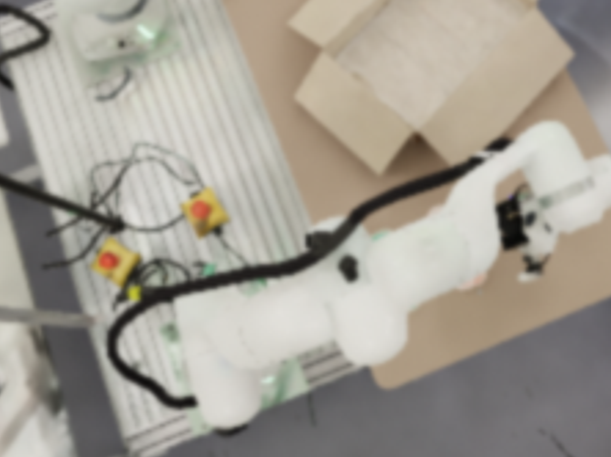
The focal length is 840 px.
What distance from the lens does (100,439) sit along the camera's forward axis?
2606mm

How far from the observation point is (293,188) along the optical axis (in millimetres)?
1862

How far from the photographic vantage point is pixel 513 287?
1.622 m

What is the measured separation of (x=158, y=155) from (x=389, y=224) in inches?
22.61

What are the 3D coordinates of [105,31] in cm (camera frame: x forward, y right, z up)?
(186.6, -44.3, 44.0)

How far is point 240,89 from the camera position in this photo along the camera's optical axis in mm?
1909

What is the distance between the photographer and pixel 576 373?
2.439 meters

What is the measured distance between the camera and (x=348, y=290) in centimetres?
122.0

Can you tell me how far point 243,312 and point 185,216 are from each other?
63.2 centimetres

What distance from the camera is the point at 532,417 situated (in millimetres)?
2441

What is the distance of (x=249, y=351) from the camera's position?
1.297m

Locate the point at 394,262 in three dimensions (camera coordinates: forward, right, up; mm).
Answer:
(1186, 126, -46)

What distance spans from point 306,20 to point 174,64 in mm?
391

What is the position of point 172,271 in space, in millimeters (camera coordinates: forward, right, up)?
(1870, -289, -89)

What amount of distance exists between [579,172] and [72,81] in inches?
46.98

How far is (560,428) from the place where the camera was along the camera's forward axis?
2.427 metres

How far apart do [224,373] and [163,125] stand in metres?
0.710
